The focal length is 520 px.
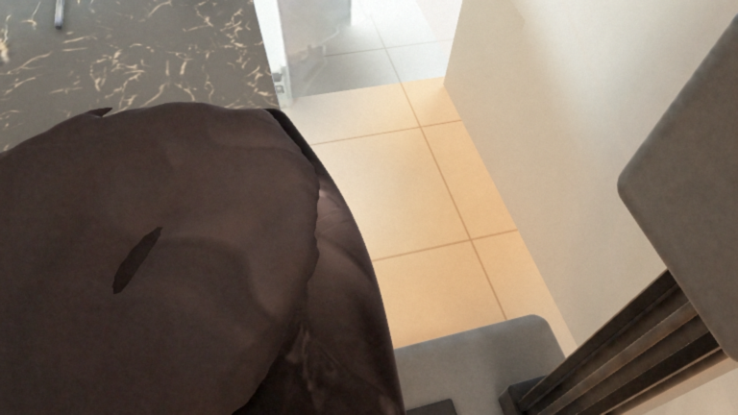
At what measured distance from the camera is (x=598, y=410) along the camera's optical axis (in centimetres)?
69.9

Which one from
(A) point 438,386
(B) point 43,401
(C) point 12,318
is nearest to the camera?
(B) point 43,401

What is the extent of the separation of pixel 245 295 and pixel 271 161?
11.6cm

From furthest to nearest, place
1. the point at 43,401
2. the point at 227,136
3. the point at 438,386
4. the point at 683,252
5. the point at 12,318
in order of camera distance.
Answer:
the point at 438,386 > the point at 227,136 > the point at 683,252 > the point at 12,318 > the point at 43,401

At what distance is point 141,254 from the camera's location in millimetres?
357

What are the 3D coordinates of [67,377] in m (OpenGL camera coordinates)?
(-0.176, -0.099, -0.301)

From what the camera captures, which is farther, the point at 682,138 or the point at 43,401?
the point at 682,138

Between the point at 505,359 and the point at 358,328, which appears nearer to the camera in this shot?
the point at 358,328

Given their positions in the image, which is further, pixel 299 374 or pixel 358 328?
pixel 358 328

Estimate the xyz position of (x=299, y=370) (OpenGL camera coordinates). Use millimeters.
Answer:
(-45, -106, -336)

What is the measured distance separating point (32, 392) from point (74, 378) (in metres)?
0.02

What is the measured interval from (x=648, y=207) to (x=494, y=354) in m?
0.79

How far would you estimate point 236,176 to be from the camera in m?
0.39

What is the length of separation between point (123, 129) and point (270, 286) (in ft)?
0.64

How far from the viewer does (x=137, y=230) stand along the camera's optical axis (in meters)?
0.37

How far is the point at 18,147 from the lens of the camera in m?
0.40

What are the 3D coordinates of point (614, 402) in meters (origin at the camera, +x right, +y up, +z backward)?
(0.314, -0.249, -0.659)

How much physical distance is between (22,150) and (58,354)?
18.2 cm

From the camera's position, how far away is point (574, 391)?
0.75 metres

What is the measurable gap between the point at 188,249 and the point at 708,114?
34.5 centimetres

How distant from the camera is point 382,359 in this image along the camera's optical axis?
35.7cm

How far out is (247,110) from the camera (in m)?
0.44

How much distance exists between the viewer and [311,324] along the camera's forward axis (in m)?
0.35
